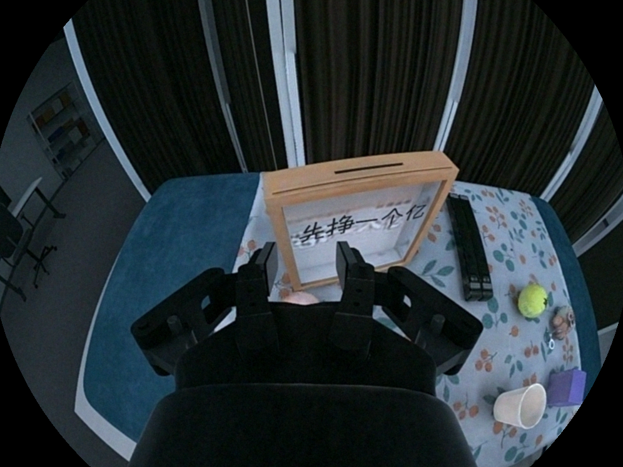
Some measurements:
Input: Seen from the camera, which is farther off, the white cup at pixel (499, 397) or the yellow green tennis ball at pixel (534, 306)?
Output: yellow green tennis ball
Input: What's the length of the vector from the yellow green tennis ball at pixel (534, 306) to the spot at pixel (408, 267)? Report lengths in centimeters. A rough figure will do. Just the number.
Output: 28
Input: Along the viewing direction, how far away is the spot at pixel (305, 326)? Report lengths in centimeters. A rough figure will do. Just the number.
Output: 7
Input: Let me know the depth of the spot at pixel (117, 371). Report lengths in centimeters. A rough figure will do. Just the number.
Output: 27
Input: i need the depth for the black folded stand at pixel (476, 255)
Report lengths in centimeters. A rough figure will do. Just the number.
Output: 36
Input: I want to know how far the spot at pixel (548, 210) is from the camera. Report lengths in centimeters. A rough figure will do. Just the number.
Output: 44
